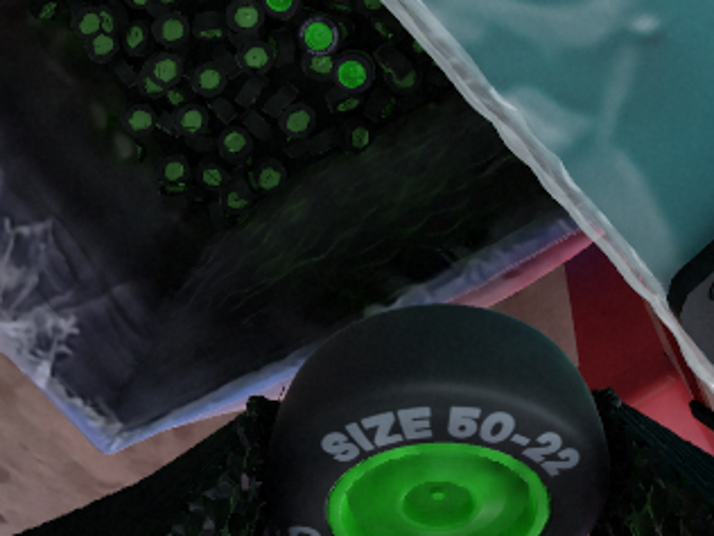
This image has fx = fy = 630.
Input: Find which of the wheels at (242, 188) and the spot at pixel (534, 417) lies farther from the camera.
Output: The wheels at (242, 188) is further.
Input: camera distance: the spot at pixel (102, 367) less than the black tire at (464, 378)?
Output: Nope.
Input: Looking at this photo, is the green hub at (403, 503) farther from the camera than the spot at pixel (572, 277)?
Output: Nope.
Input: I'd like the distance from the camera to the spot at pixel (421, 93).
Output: It's 77.1 cm away.
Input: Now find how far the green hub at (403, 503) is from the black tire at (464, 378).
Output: roughly 2.6 cm
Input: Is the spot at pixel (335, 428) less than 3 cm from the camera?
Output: Nope.
